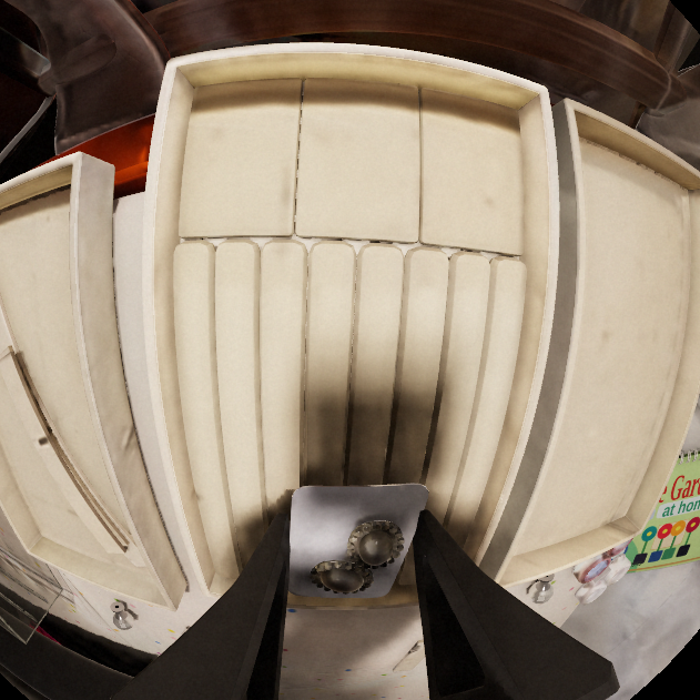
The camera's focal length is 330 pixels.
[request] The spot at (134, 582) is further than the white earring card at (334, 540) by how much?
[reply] 4 cm
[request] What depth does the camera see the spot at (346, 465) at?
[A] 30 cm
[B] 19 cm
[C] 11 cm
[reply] C
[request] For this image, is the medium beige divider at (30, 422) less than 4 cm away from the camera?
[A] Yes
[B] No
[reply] B
